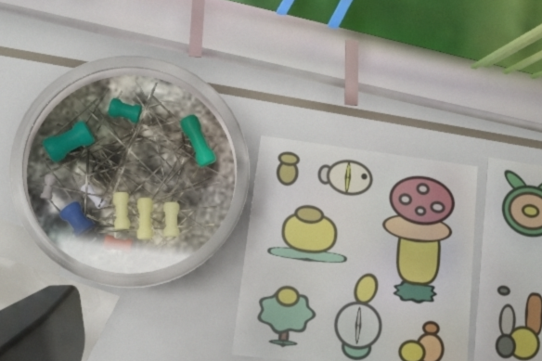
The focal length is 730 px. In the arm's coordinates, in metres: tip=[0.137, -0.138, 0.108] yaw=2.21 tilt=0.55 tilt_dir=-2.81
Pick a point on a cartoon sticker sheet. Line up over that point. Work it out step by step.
Cartoon sticker sheet: at (323, 241)
Spot straight below the gripper: (264, 311)
Gap right in the picture ≈ 0.019 m
Gap up in the picture ≈ 0.022 m
Picture right, in the arm's axes = (cos(yaw), sin(yaw)) = (cos(2.21), sin(2.21)) = (-0.597, 0.803)
Picture up, in the arm's axes = (-sin(yaw), cos(yaw)) = (-0.803, -0.597)
Move = gap right * picture right + gap up * picture up = 0.019 * (-0.597, 0.803) + 0.022 * (-0.803, -0.597) = (-0.029, 0.002) m
New position = tip + move = (0.137, -0.138) + (-0.029, 0.002) = (0.108, -0.136) m
Distance to move = sqrt((-0.029)^2 + 0.002^2) = 0.029 m
Lined up already (within 0.02 m)? 0.029 >= 0.02, so no
